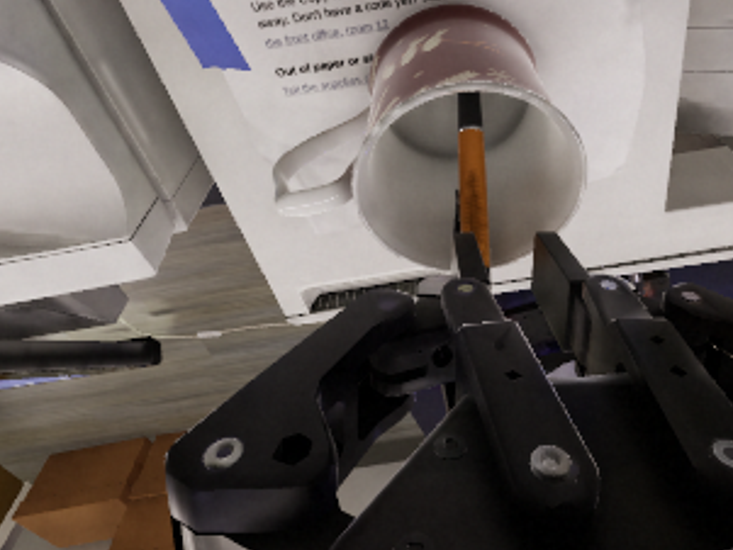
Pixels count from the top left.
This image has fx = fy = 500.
Please compute the straight-line distance between the point at (498, 278) and the point at (627, 54). Give it in mm.
178 mm
Depth of the point at (498, 278) from the viewer? Give it in mm.
357 mm
Depth reading at the point at (627, 54)? Give it in mm.
228 mm
Compared with the point at (466, 227), is the point at (342, 385) closer to the camera? Answer yes or no.
Yes
Give the depth of the point at (687, 517) relative to the camera. Give it in mm.
68 mm
I want to know how far the point at (692, 327) is from the camera. Give it in mm.
108 mm
Please estimate how far the point at (692, 327) lies from the point at (466, 227). Give it in mm.
111 mm
